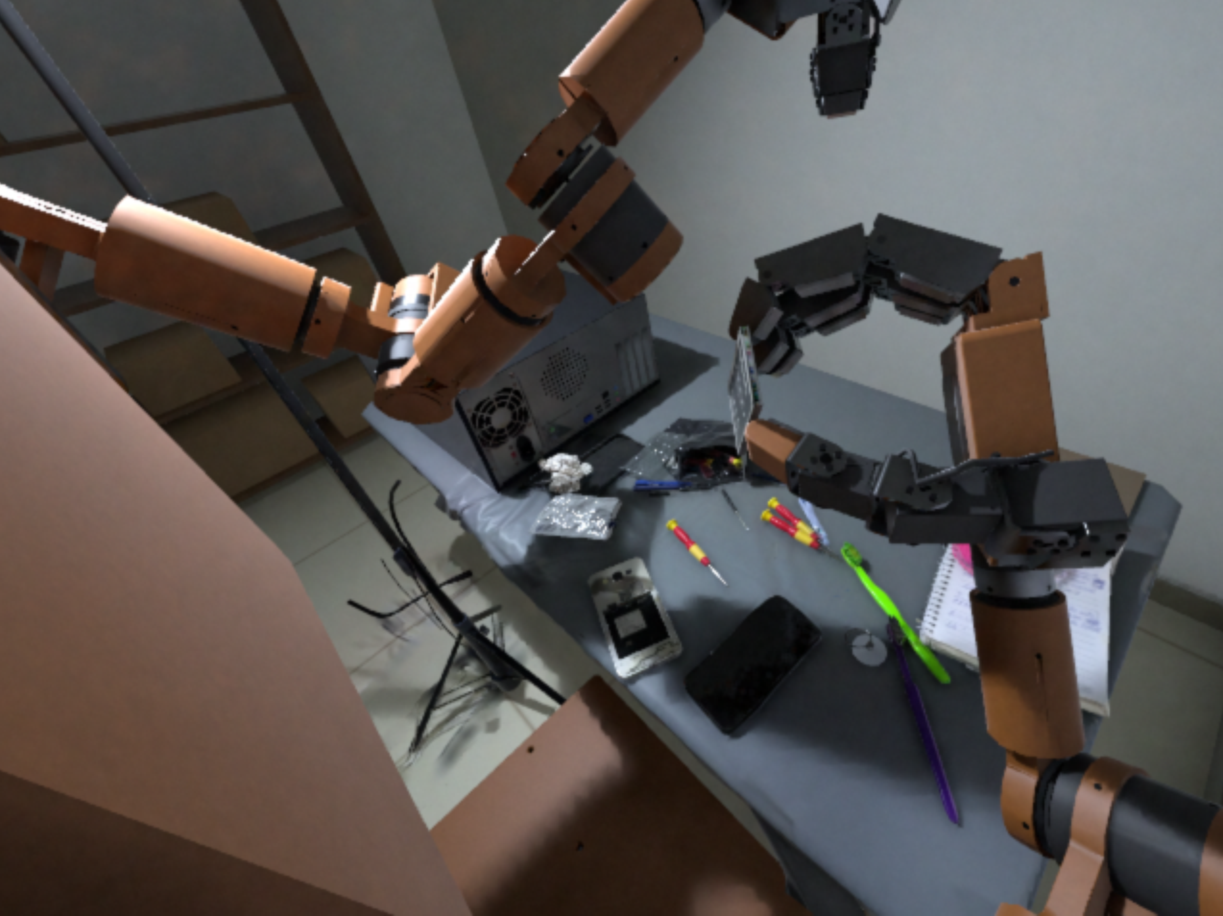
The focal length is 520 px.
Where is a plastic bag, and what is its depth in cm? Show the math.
Pixel: (586, 507)
Edges: (539, 513), (614, 519)
Size in pixels = sqrt((614 - 539)**2 + (519 - 513)**2) = 75 px
Physical size ~ 10.7 cm
Depth = focal length * physical size / size in pixels = 520 * 10.7 / 75 = 74.2 cm
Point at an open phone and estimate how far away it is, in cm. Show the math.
Pixel: (632, 621)
Edges: (603, 630), (662, 604)
Size in pixels = sqrt((662 - 603)**2 + (630 - 604)**2) = 64 px
Physical size ~ 7.2 cm
Depth = focal length * physical size / size in pixels = 520 * 7.2 / 64 = 58.5 cm
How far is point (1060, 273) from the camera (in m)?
1.059
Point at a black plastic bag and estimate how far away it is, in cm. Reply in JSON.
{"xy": [713, 434], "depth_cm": 76.9}
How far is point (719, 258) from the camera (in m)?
1.687
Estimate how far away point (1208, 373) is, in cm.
98.1
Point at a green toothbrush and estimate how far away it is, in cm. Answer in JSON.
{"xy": [851, 550], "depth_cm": 61.3}
